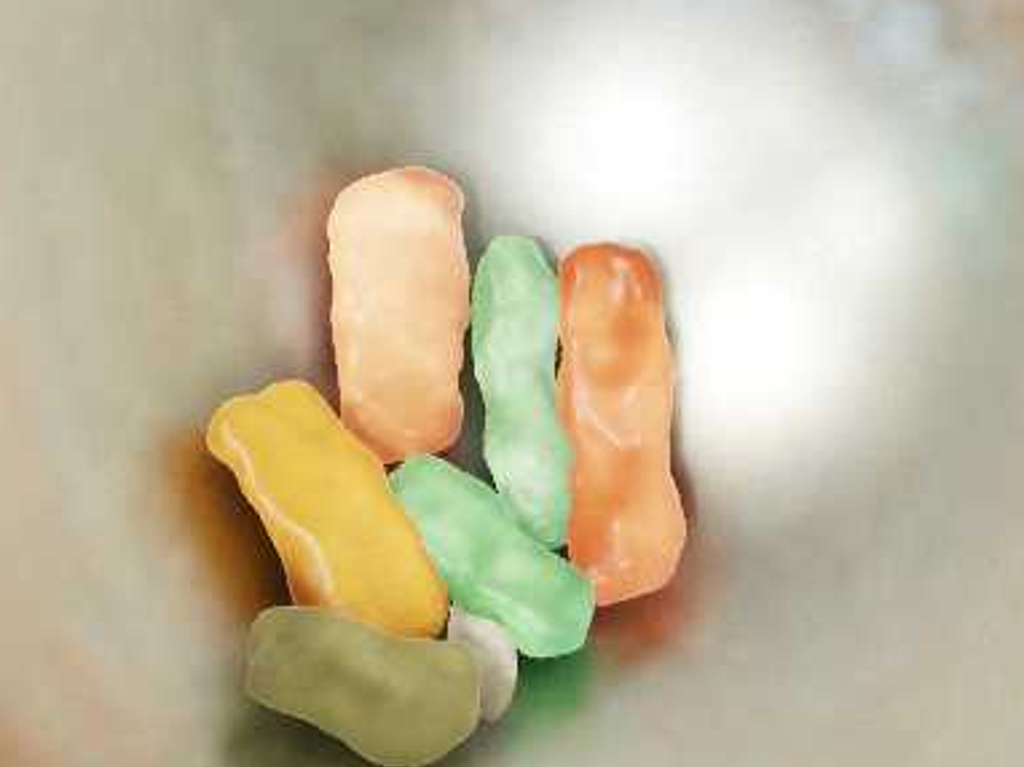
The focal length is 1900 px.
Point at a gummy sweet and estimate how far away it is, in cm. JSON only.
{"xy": [599, 360], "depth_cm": 19.4}
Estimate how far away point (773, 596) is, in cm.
18.5
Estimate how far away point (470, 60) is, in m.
0.202
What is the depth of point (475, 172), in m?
0.204
